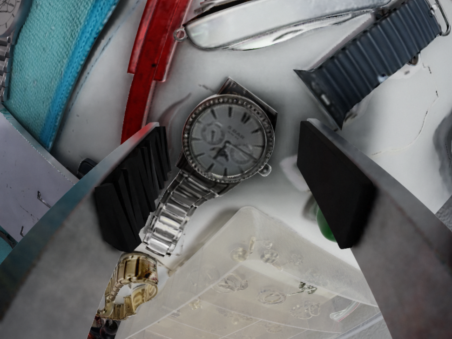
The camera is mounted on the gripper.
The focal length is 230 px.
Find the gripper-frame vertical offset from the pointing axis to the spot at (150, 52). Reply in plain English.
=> In gripper coordinates, the vertical correction needed to align with the spot at (150, 52) is 3.7 cm up.
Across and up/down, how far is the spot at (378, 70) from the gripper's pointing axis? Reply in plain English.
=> Aligning the claw with the spot at (378, 70) in the gripper's own frame takes 6.2 cm to the right and 3.3 cm up.
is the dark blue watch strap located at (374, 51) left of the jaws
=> No.
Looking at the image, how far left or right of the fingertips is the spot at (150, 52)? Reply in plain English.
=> Should be 3.3 cm to the left.
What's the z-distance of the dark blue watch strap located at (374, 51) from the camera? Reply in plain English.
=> 7.5 cm, roughly.
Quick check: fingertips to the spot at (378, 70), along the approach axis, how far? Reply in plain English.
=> About 0.5 cm along the axis.
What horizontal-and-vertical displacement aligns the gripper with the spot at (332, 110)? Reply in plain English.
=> Adjust 4.3 cm to the right and 1.3 cm up.
